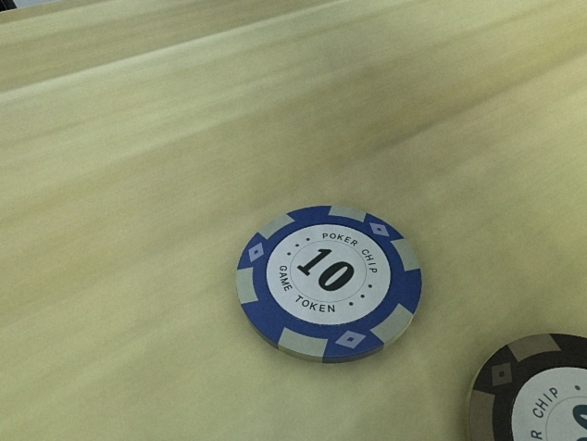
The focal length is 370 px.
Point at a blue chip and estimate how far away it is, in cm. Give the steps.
Pixel: (336, 307)
Endpoints: (236, 284), (421, 284)
Span in the image = 421 − 236 = 185 px
True span ≈ 3.9 cm
Depth = focal length × true span ÷ span in the image = 370 × 3.9 ÷ 185 = 7.8 cm
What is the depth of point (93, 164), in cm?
11.2
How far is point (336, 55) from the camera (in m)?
0.156
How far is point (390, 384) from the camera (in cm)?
6.8
